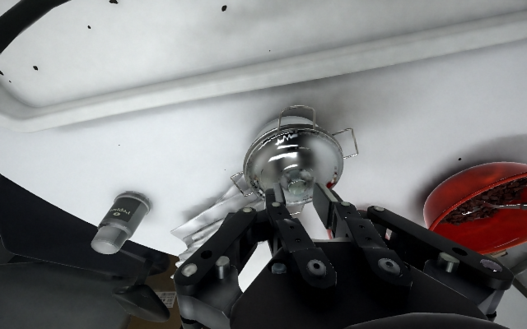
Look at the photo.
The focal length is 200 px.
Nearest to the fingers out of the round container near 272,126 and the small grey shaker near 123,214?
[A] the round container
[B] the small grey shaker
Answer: [A]
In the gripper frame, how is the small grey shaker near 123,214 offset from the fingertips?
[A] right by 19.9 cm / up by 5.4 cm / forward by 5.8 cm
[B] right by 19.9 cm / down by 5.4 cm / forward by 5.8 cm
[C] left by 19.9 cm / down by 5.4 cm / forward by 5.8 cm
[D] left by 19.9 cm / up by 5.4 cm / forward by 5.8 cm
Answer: [C]
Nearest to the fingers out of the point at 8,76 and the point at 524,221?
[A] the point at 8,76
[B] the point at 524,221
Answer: [A]
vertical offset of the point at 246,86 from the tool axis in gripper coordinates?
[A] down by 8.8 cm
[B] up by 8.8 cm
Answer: [B]
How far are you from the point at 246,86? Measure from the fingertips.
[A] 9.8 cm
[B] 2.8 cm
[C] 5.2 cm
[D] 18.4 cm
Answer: [A]
